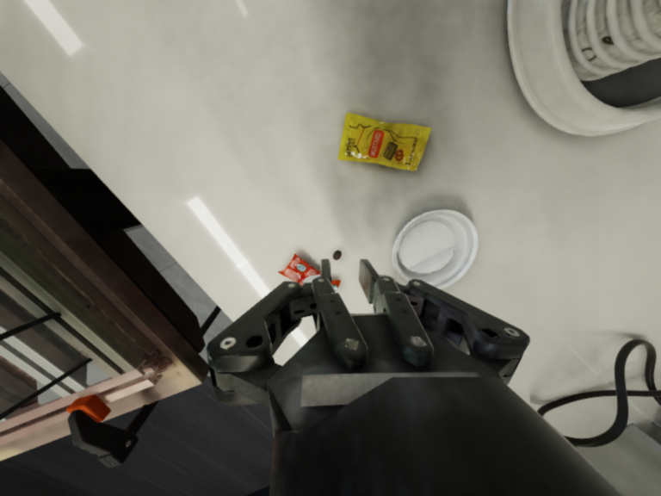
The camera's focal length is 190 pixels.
camera range to the small yellow packet located at column 391, row 145 = 17.7 centimetres.
the white lid located at column 423, row 249 camera range = 21.9 centimetres.
camera proximity the black cable located at column 622, row 359 vs the point at column 459, row 145 = The point at column 459, row 145.
the point at column 114, row 300 observed depth = 25.5 centimetres.
the point at column 518, row 187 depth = 20.7 centimetres.
